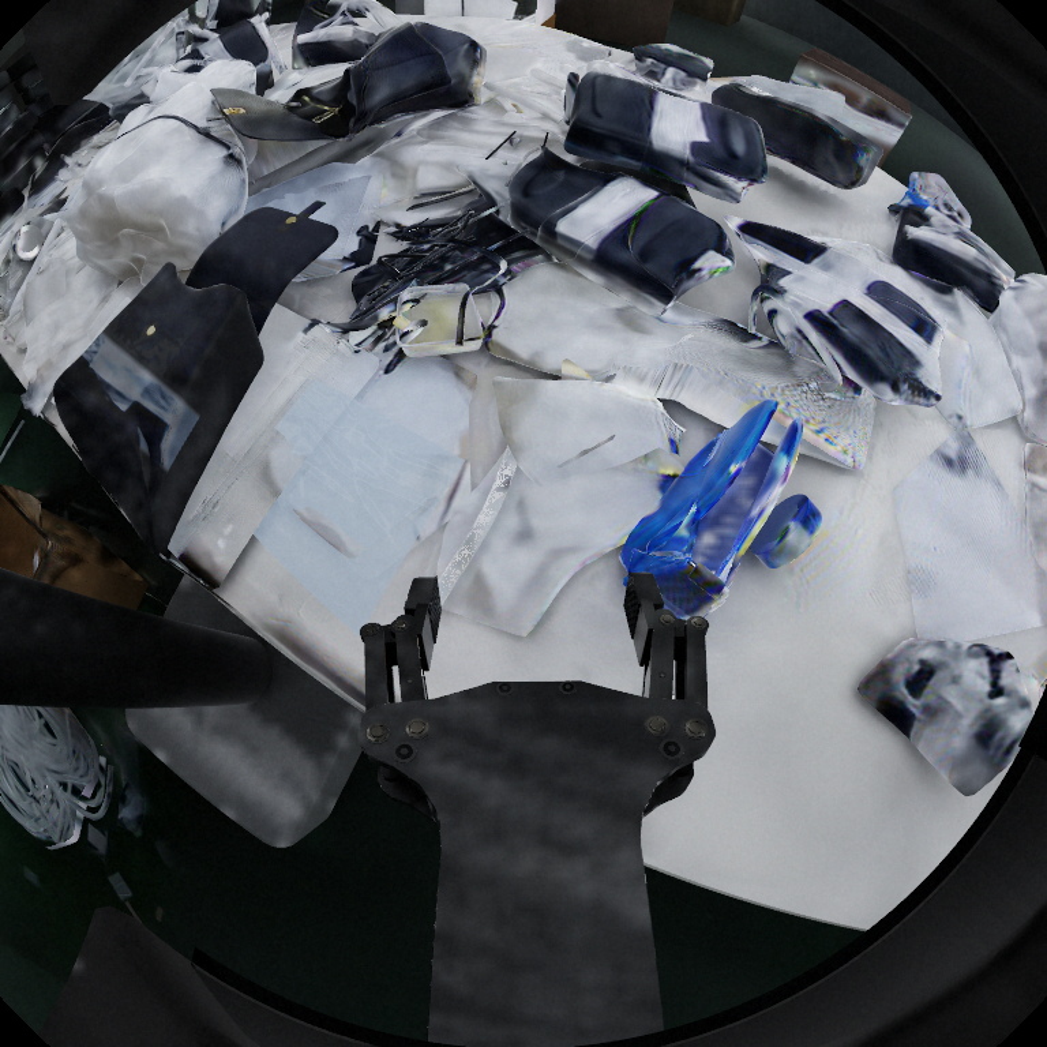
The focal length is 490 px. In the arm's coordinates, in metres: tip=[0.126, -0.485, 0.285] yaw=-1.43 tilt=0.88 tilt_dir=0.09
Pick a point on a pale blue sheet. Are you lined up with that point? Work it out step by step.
Pale blue sheet: pixel (357, 458)
Spot straight below the gripper: (512, 637)
Gap right in the image ≈ -0.147 m
Gap up in the image ≈ 0.163 m
Image right, in the arm's axes = (cos(yaw), sin(yaw)) = (cos(-1.43), sin(-1.43)) = (0.140, -0.990)
Image up, in the arm's axes = (-sin(yaw), cos(yaw)) = (0.990, 0.140)
Move = gap right × image right + gap up × image up = -0.147 × (0.140, -0.990) + 0.163 × (0.990, 0.140) = (0.141, 0.168) m
Target = tip + move = (0.126, -0.485) + (0.141, 0.168) = (0.267, -0.317) m
Distance to move = √(0.141² + 0.168²) = 0.219 m
Lined up (within 0.02 m)? 0.219 ≥ 0.02, so no
